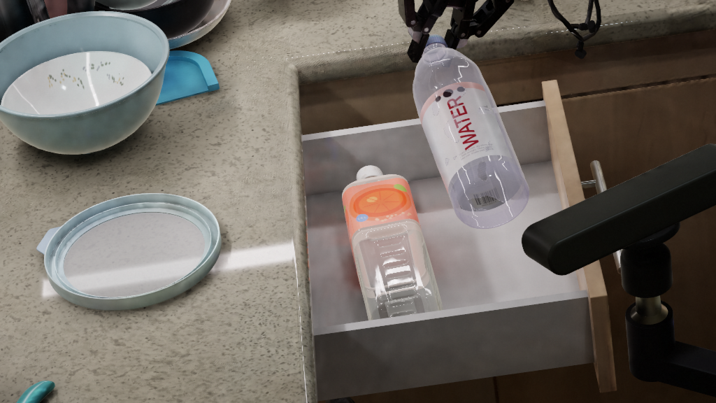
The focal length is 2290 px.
Query: Measure the spot at pixel [479, 93] to the clear plastic bottle seen at [397, 238], straight line.
Result: The actual distance between the spot at pixel [479, 93] and the clear plastic bottle seen at [397, 238] is close to 18 centimeters.
Query: Measure the turquoise knife seen at [40, 390] to the light blue round lid seen at [107, 269], straight line.
Result: The actual distance between the turquoise knife seen at [40, 390] and the light blue round lid seen at [107, 269] is close to 20 centimeters.
Query: Measure the spot at pixel [36, 285] to the water bottle seen at [460, 92], straight line.
Result: The actual distance between the spot at pixel [36, 285] and the water bottle seen at [460, 92] is close to 49 centimeters.
Query: Measure the spot at pixel [286, 346] to the spot at pixel [347, 359], straight line.
Result: The actual distance between the spot at pixel [286, 346] and the spot at pixel [347, 359] is close to 13 centimeters.
Query: Measure the spot at pixel [17, 338] to the spot at pixel [377, 147], straight line.
Result: The actual distance between the spot at pixel [17, 338] and the spot at pixel [377, 147] is close to 53 centimeters.
Query: Let me know whether the water bottle seen at [460, 92] is farther from the camera than 590 centimeters. Return a boolean.
Result: false
Query: how far away is the light blue round lid seen at [107, 269] from the camera in this shot
Result: From the lens, the light blue round lid seen at [107, 269] is about 241 centimeters away.
